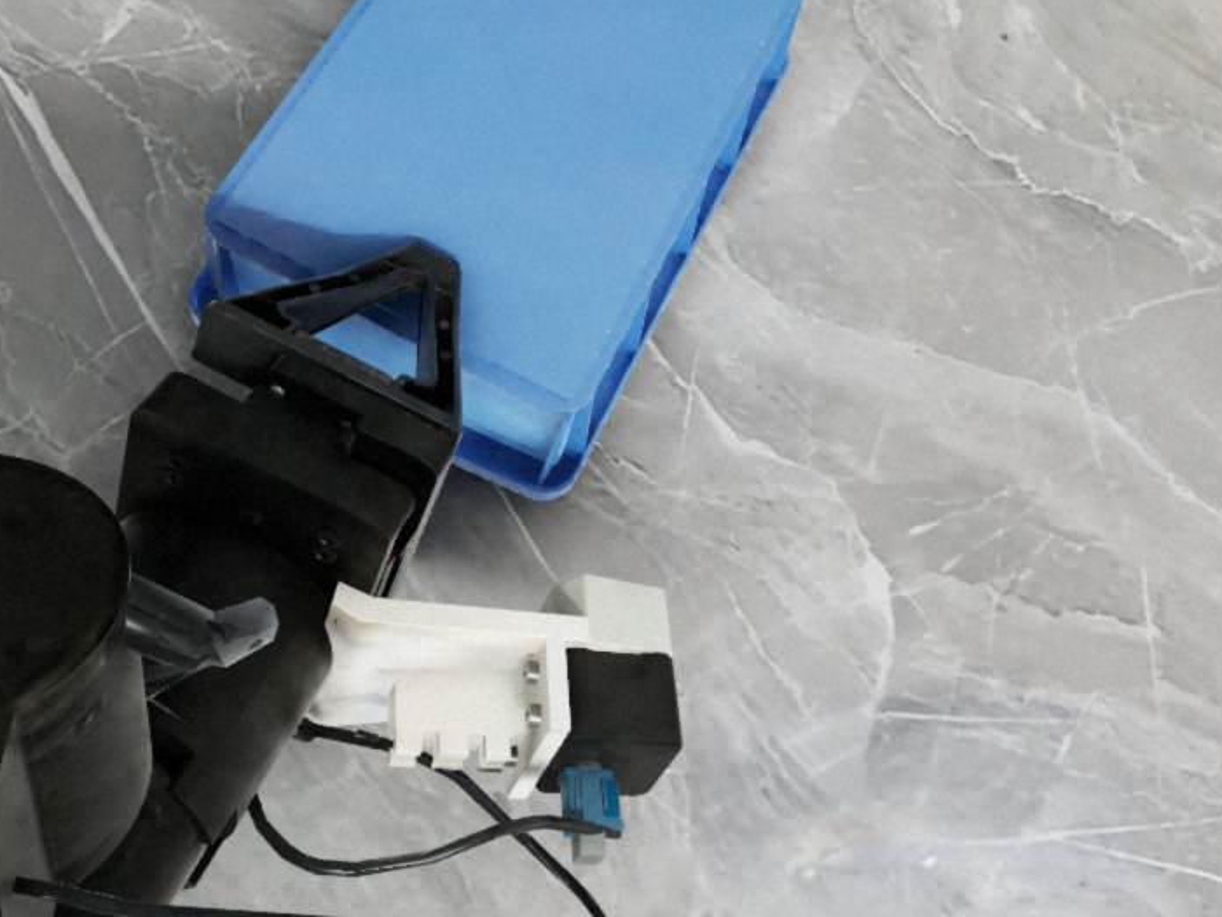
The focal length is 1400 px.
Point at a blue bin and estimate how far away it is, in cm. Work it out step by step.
Location: (550, 18)
Edge pixels: (317, 53), (694, 249)
Apparent span = sqrt((694 - 317)^2 + (249 - 53)^2) = 425 px
Real span ≈ 13.7 cm
Depth = focal length * real span / apparent span = 1400 * 13.7 / 425 = 45.1 cm
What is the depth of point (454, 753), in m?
0.33
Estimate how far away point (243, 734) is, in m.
0.30
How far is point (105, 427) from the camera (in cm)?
43.8
